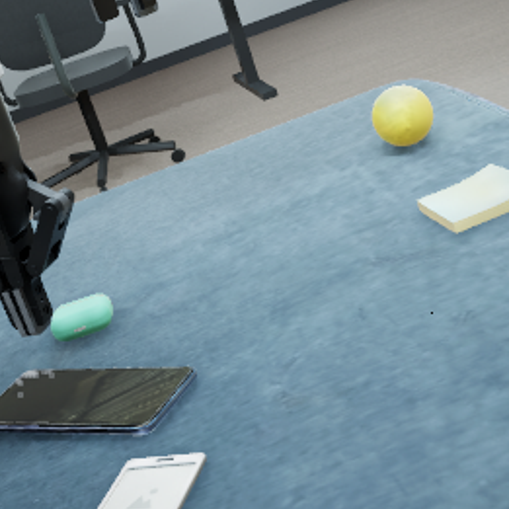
width of the yellow ball in scene:
6.0cm
the yellow ball observed depth:
104.1cm
camera range to the white rounded rectangular slab:
62.1cm
